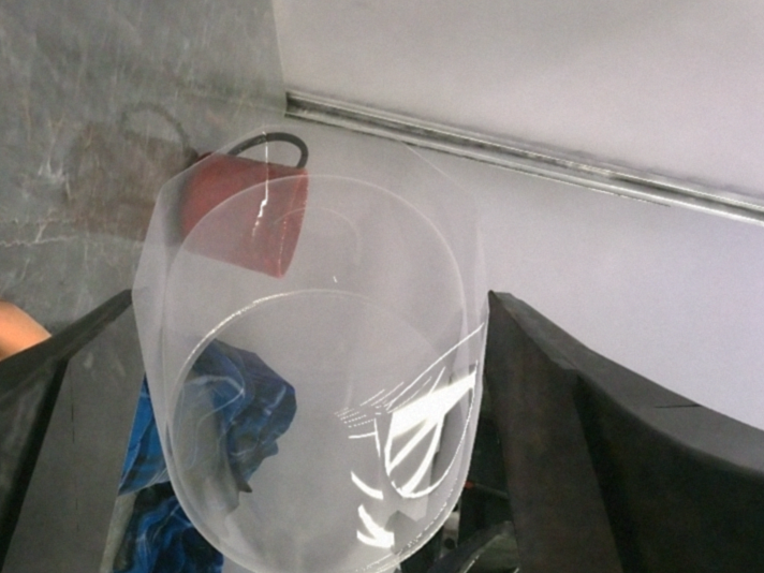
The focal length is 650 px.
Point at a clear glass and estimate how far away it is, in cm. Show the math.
Position in the image: (357, 292)
Opposite edges: (141, 351), (485, 351)
Size in the image = 485 − 141 = 344 px
Actual size ≈ 6.2 cm
Depth = focal length × actual size ÷ size in the image = 650 × 6.2 ÷ 344 = 11.7 cm
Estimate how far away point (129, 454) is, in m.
0.342
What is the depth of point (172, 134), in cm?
45.2
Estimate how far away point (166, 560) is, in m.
0.656
